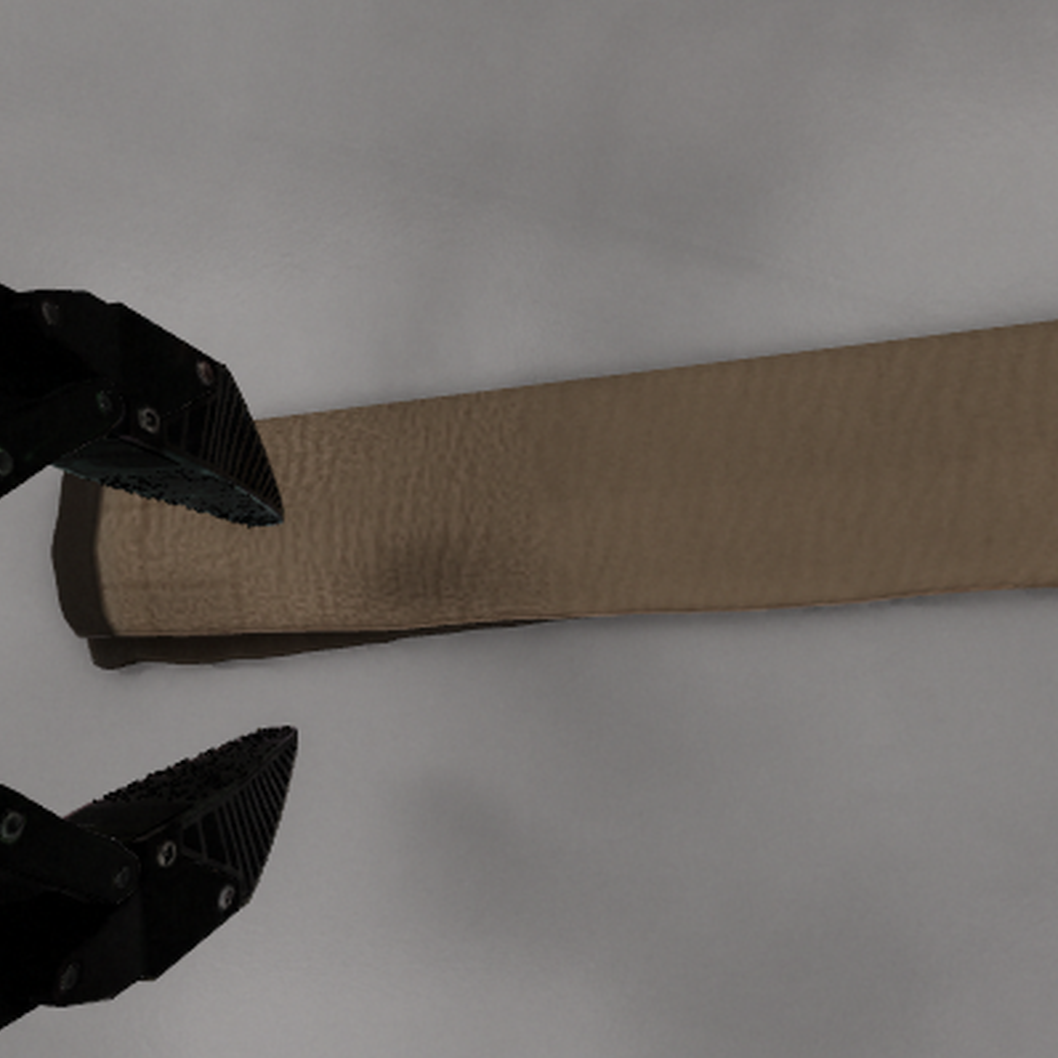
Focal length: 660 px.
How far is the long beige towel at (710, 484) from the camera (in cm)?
22.3
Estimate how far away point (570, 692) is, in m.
0.230
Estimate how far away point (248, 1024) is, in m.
0.244
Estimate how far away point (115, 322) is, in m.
0.116
